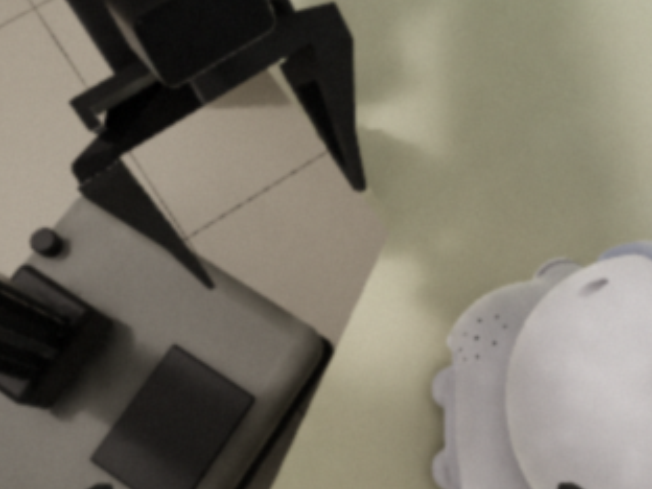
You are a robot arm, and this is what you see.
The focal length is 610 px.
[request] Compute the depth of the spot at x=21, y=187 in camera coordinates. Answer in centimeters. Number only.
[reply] 122.6
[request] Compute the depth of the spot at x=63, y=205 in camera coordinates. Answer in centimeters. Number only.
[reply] 120.8
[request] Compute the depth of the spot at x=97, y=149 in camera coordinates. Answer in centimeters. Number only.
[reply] 30.7
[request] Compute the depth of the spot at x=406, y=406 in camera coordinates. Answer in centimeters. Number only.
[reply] 32.8
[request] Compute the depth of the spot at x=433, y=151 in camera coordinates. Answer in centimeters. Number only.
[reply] 38.3
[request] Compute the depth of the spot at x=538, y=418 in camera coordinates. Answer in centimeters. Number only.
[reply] 17.4
